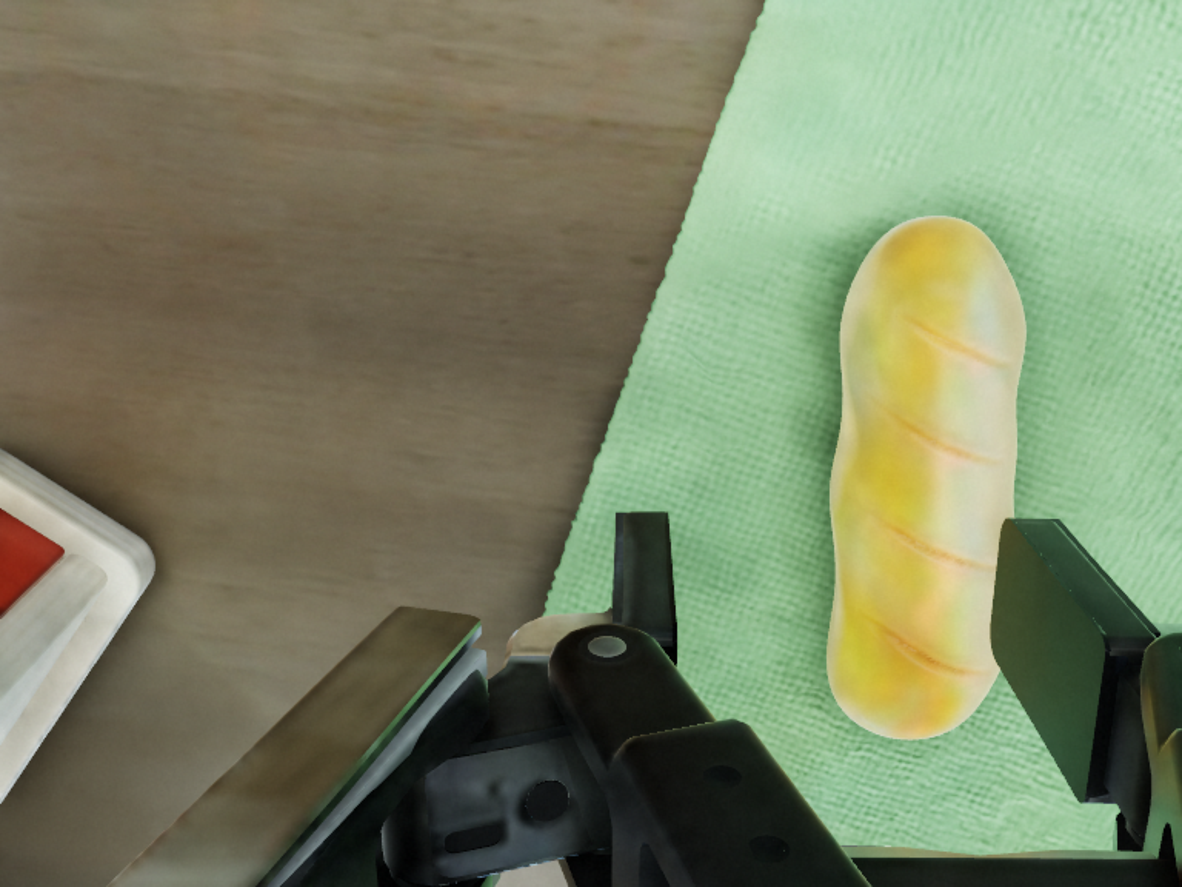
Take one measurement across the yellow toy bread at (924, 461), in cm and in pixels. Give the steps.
Actual size ≈ 9.6 cm
Endpoints: (905, 738), (941, 215)
Size in pixels = √((941 - 905)² + (738 - 215)²) = 524 px
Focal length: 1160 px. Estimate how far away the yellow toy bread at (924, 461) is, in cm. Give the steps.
Depth = focal length · actual size / size in pixels = 1160 · 9.6 / 524 = 21.3 cm
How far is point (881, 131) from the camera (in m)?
0.20
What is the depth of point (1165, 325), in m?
0.21
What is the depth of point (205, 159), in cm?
20.8
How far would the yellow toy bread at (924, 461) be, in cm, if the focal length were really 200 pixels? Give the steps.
Depth = focal length · actual size / size in pixels = 200 · 9.6 / 524 = 3.7 cm
